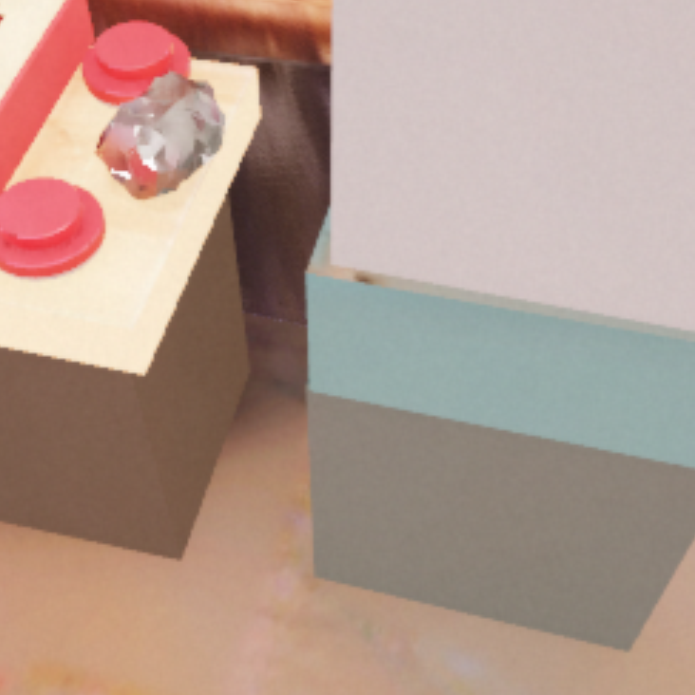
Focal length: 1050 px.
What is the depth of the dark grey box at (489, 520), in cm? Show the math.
True size ≈ 33.3 cm
Edges: (311, 480), (679, 563)
Apparent size = √((679 - 311)² + (563 - 480)²) = 377 px
Depth = focal length · true size / apparent size = 1050 · 33.3 / 377 = 92.7 cm
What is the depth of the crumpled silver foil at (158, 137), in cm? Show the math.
True size ≈ 10.3 cm
Edges: (113, 176), (213, 91)
Apparent size = √((213 - 113)² + (176 - 91)²) = 131 px
Depth = focal length · true size / apparent size = 1050 · 10.3 / 131 = 82.6 cm
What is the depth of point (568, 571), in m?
0.98
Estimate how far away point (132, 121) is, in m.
0.80
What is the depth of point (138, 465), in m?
1.00
